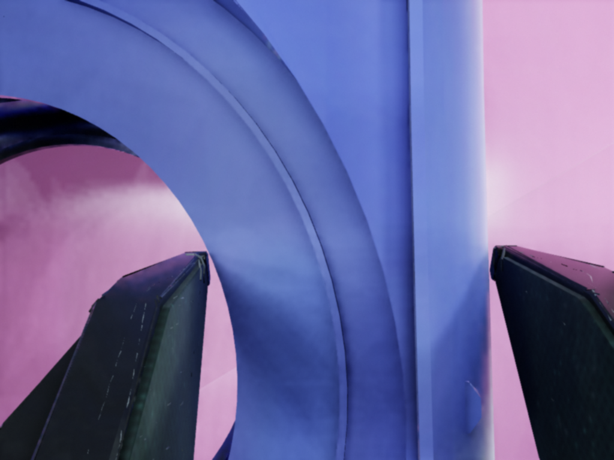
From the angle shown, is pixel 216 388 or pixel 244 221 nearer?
pixel 244 221

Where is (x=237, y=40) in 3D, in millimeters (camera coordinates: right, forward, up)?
(-10, 98, 28)

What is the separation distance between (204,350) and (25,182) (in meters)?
0.078

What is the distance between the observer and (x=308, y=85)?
0.072m

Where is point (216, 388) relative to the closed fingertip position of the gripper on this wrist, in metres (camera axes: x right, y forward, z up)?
(-0.034, 0.090, -0.042)

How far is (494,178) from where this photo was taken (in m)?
0.184

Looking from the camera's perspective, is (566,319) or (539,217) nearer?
(566,319)

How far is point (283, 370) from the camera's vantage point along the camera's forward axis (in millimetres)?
100

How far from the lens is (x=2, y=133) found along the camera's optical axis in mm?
168

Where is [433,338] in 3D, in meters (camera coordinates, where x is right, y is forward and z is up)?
(0.014, 0.071, -0.012)

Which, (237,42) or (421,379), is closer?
(421,379)

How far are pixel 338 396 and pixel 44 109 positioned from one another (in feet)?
0.361

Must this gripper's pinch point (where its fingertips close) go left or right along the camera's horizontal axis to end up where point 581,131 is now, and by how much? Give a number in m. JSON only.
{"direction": "right", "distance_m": 0.069}

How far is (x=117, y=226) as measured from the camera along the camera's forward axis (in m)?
0.201

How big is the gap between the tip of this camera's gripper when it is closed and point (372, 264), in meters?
0.011

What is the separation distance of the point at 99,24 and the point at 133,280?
46 millimetres

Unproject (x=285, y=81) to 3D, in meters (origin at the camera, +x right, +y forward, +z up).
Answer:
(-0.003, 0.096, 0.022)

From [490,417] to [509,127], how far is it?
0.116 metres

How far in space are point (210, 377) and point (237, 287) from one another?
10.1 cm

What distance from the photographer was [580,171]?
0.593 feet

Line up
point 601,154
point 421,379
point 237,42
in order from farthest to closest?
point 601,154, point 237,42, point 421,379

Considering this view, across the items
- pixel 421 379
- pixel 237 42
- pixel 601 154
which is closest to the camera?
pixel 421 379

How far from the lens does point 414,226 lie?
71mm

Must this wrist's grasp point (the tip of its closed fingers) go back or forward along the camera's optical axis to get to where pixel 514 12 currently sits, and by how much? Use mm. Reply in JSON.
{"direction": "forward", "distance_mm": 80}

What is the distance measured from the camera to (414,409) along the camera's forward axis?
73 mm

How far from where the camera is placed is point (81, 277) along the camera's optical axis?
0.663 feet

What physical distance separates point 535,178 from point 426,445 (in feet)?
0.422
